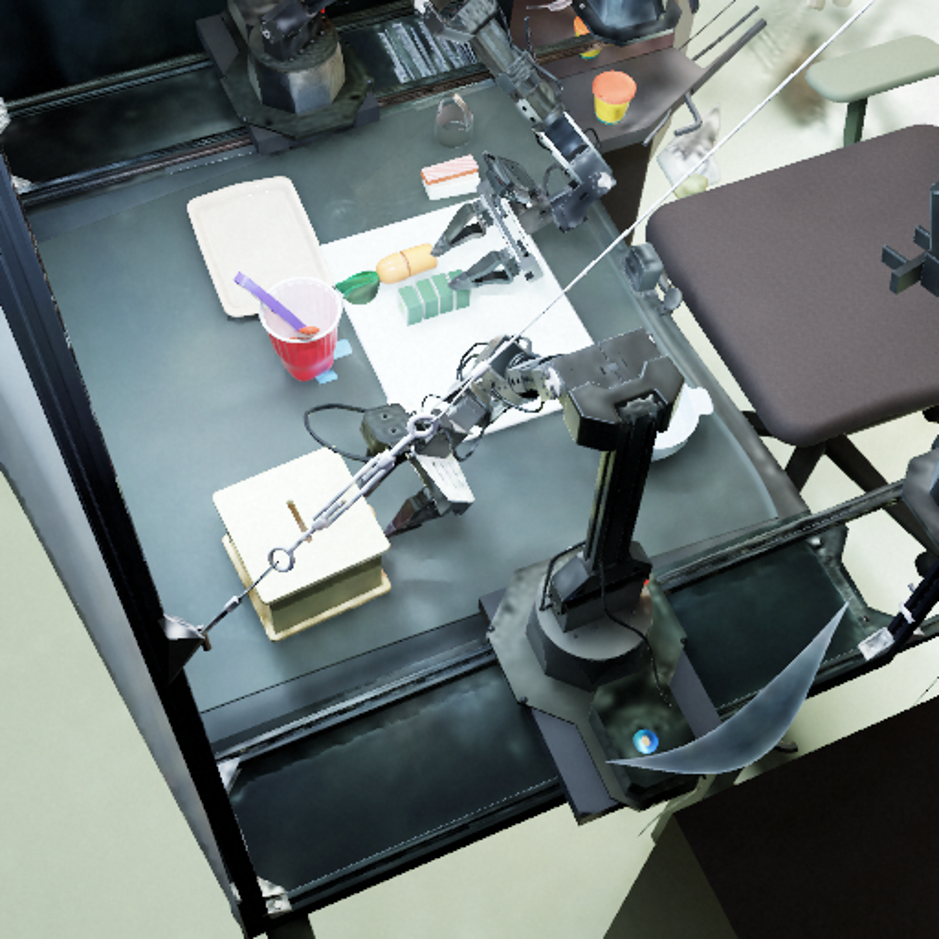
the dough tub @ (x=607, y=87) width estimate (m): 0.06
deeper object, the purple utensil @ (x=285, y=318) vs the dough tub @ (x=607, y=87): dough tub
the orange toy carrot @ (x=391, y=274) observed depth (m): 1.70
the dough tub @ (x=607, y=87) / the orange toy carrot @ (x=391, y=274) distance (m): 0.64
